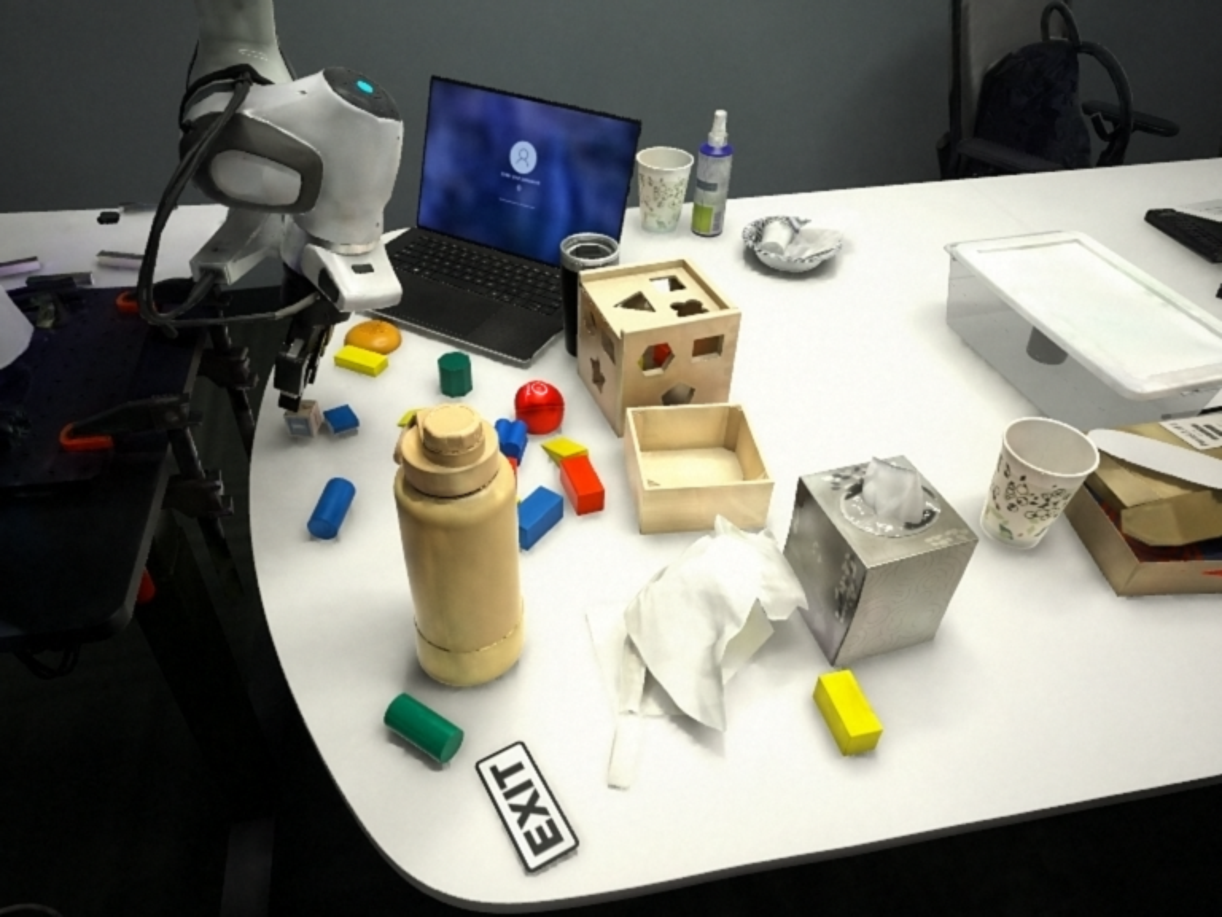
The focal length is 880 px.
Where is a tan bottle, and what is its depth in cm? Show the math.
Position in the image: (471, 538)
Endpoints: (408, 577), (520, 565)
Span in pixels = sqrt((520 - 408)^2 + (577 - 565)^2) = 113 px
Physical span: about 8.7 cm
Distance = focal length * physical span / span in pixels = 880 * 8.7 / 113 = 67.8 cm
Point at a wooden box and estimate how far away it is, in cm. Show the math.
Position in the image: (688, 446)
Endpoints: (626, 472), (766, 463)
Span in pixels = sqrt((766 - 626)^2 + (472 - 463)^2) = 140 px
Physical span: about 14.8 cm
Distance = focal length * physical span / span in pixels = 880 * 14.8 / 140 = 93.0 cm
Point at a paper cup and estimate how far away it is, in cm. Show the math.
Position in the image: (1055, 464)
Endpoints: (984, 532), (1069, 425)
Span in pixels = sqrt((1069 - 984)^2 + (532 - 425)^2) = 137 px
Physical span: about 13.3 cm
Distance = focal length * physical span / span in pixels = 880 * 13.3 / 137 = 85.4 cm
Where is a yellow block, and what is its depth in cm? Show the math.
Position in the image: (860, 728)
Endpoints: (825, 723), (867, 702)
Span in pixels = sqrt((867 - 825)^2 + (723 - 702)^2) = 47 px
Physical span: about 3.9 cm
Distance = focal length * physical span / span in pixels = 880 * 3.9 / 47 = 73.0 cm
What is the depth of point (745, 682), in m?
0.759
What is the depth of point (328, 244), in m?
0.801
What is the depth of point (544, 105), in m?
1.222
